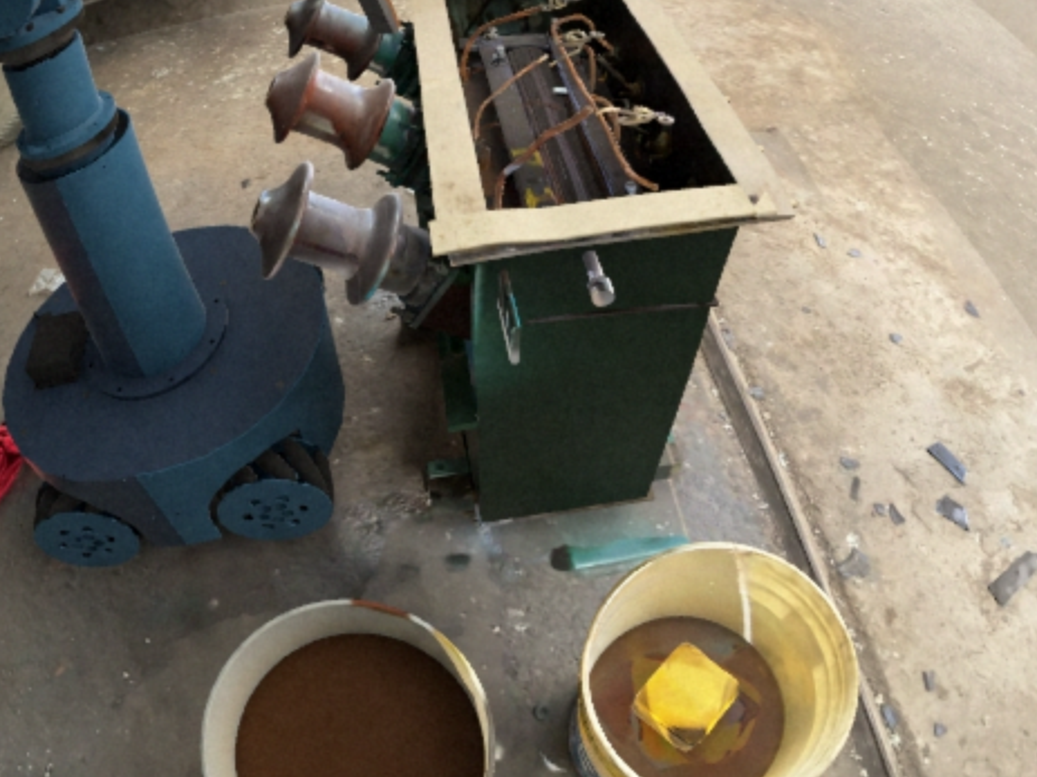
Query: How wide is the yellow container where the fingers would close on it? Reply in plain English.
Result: The estimated width of the yellow container is 95 mm.
